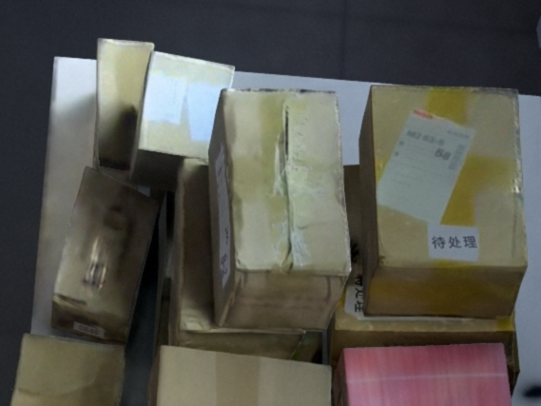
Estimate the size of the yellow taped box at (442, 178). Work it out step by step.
Actual span: about 25.6 cm
Endpoints: (440, 86), (446, 317)
Apparent span = sqrt((446 - 440)^2 + (317 - 86)^2) = 231 px
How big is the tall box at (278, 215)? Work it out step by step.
Actual span: about 27.3 cm
Endpoints: (273, 88), (284, 329)
Apparent span = sqrt((284 - 273)^2 + (329 - 88)^2) = 241 px
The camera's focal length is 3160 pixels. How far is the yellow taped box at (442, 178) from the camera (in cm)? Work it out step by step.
Distance = focal length * actual span / apparent span = 3160 * 25.6 / 231 = 350.2 cm
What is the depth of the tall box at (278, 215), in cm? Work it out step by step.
Distance = focal length * actual span / apparent span = 3160 * 27.3 / 241 = 358.0 cm
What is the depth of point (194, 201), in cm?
361.7
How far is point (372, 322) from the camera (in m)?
3.52
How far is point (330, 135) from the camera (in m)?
3.47
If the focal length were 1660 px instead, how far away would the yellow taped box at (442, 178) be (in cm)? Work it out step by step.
Distance = focal length * actual span / apparent span = 1660 * 25.6 / 231 = 184.0 cm
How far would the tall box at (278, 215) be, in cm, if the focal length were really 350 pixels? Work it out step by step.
Distance = focal length * actual span / apparent span = 350 * 27.3 / 241 = 39.6 cm
